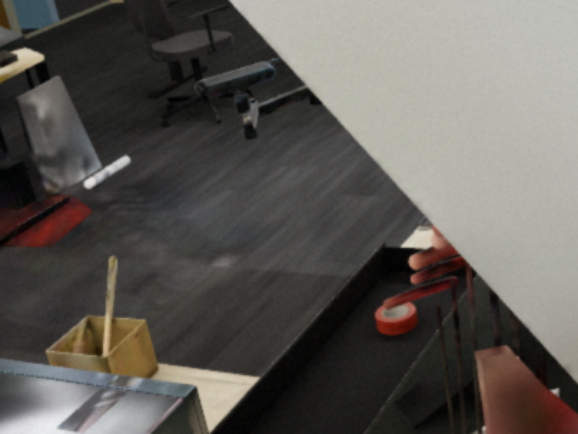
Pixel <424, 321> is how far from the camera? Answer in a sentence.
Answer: Its depth is about 4.4 feet.
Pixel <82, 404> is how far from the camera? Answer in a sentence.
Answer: Its depth is about 4.5 feet.
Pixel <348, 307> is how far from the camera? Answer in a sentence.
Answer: Its depth is about 4.5 feet.
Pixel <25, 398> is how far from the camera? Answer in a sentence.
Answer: Its depth is about 4.6 feet.
